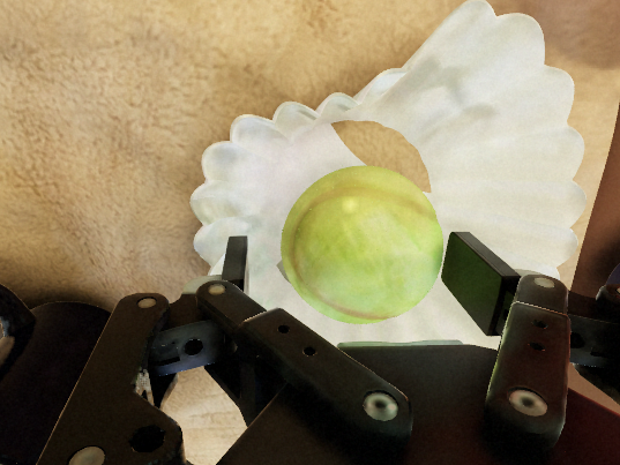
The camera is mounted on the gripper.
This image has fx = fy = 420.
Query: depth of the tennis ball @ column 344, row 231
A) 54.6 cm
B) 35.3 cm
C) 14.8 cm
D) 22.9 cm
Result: C)
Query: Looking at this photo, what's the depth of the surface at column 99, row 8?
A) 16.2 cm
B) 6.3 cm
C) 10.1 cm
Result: A)
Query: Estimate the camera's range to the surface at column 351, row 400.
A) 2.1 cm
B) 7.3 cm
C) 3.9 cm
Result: B)
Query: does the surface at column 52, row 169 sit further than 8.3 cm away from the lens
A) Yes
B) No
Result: A)
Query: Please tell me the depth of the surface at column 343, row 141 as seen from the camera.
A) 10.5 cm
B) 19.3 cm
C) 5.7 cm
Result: B)
